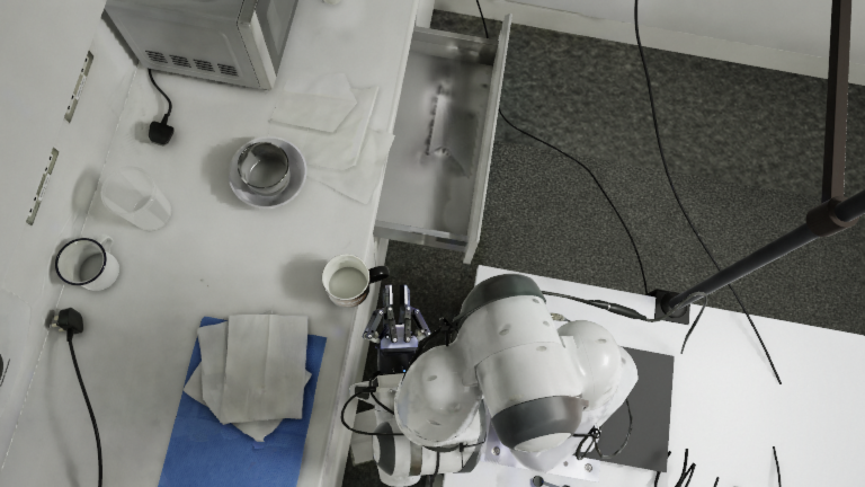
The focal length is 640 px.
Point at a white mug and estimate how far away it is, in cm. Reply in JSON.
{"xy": [74, 259], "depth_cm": 126.2}
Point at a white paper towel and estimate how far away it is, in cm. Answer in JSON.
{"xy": [258, 375], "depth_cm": 123.8}
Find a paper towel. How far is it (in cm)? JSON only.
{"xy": [344, 140], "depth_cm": 139.8}
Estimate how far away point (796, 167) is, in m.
2.454
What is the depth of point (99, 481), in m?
1.134
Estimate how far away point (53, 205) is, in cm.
120.0
